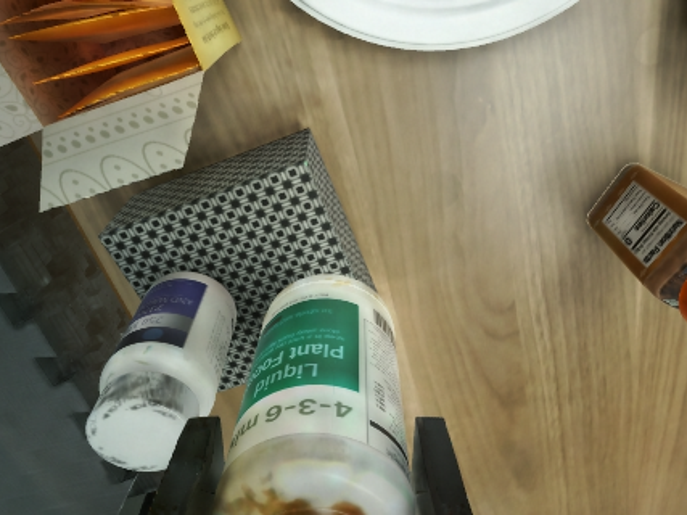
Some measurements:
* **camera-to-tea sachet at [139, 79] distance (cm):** 20.1
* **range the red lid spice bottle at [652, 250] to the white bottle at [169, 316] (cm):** 22.4
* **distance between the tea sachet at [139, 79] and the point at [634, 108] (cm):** 24.6
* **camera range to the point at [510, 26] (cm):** 24.2
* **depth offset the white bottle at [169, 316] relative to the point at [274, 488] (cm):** 12.7
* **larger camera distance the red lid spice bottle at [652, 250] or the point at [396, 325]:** point at [396, 325]
